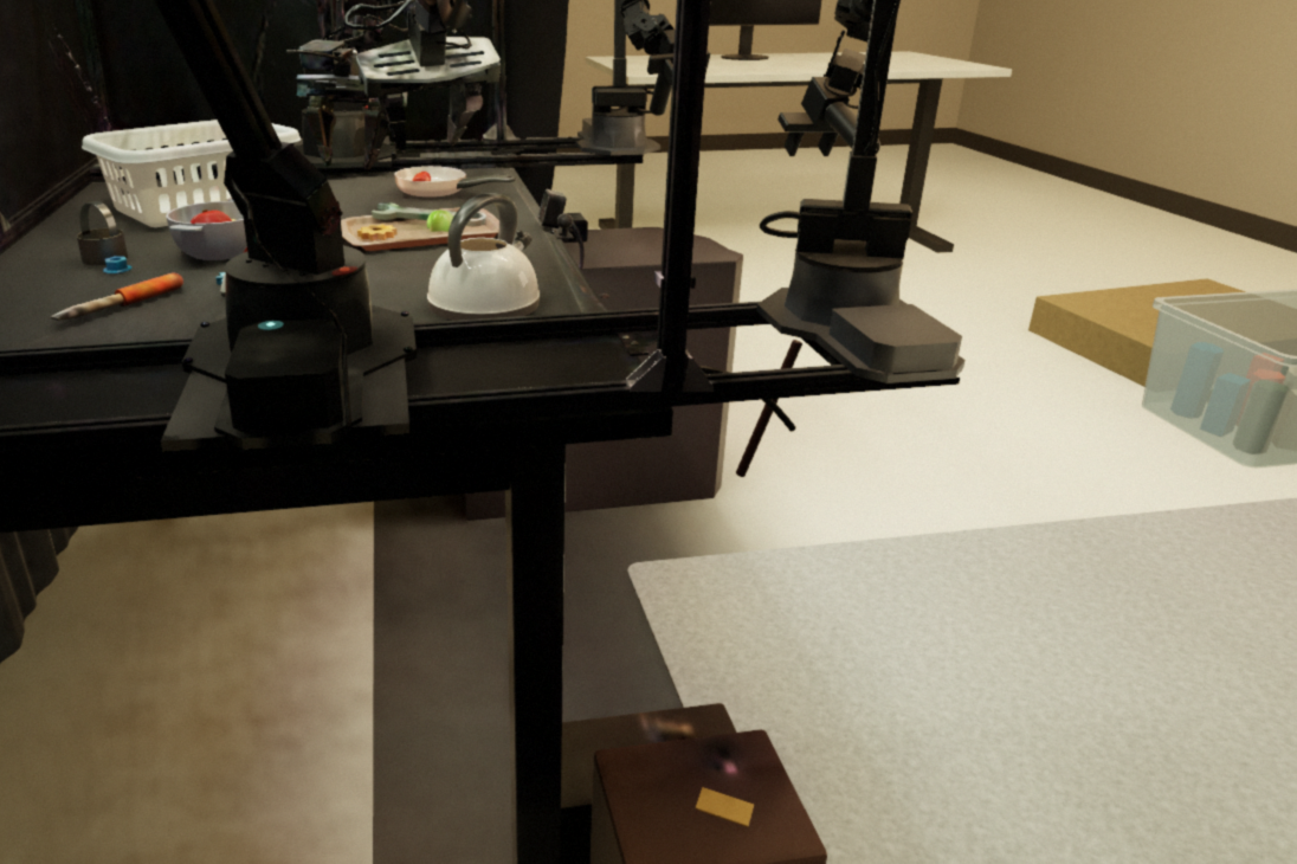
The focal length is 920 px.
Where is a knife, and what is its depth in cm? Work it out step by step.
Position in the image: (118, 296)
Endpoints: (52, 318), (182, 279)
Span in the image = sqrt((182 - 52)**2 + (318 - 279)**2) = 136 px
Real span ~ 15.2 cm
Depth = focal length * real span / span in the image = 920 * 15.2 / 136 = 102.8 cm
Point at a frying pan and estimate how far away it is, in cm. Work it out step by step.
Position in the image: (457, 178)
Endpoints: (395, 181), (513, 181)
Span in the image = 513 - 395 = 118 px
Real span ~ 19.2 cm
Depth = focal length * real span / span in the image = 920 * 19.2 / 118 = 149.7 cm
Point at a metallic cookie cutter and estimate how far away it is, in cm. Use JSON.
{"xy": [99, 239], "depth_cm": 114.6}
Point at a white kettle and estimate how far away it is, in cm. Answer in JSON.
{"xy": [475, 289], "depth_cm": 96.2}
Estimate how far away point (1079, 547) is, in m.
1.906
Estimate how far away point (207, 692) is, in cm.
153.8
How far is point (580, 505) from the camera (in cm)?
203.8
